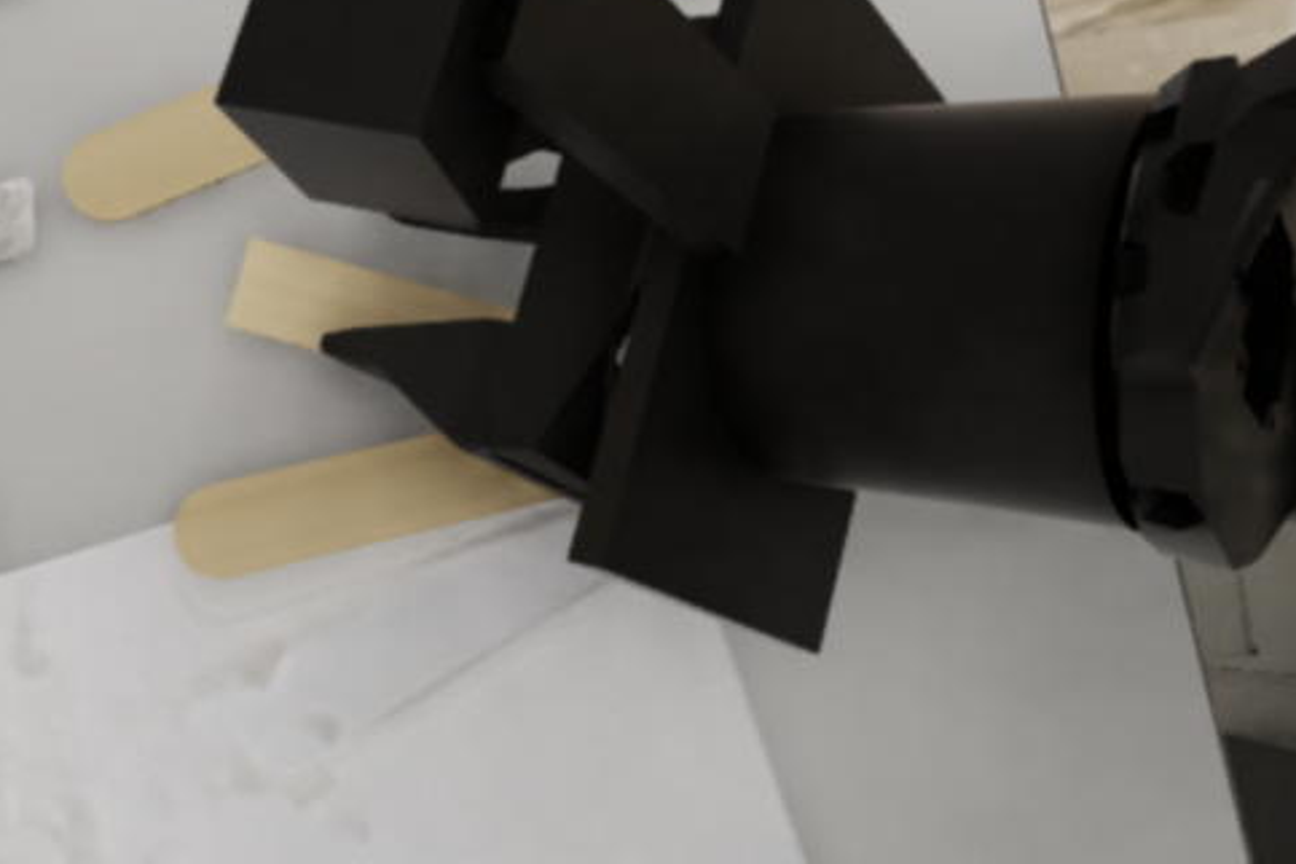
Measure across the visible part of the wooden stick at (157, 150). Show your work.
Physical span ~ 1.9 cm
Edges: (141, 113), (177, 197)
Apparent span = sqrt((177 - 141)**2 + (197 - 113)**2) = 91 px
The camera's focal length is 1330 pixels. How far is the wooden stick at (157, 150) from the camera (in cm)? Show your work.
Depth = focal length * physical span / apparent span = 1330 * 1.9 / 91 = 27.8 cm
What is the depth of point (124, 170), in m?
0.272
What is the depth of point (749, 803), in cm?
27.4
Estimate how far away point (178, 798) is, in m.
0.260
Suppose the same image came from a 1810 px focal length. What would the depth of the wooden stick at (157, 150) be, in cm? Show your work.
Depth = focal length * physical span / apparent span = 1810 * 1.9 / 91 = 37.8 cm
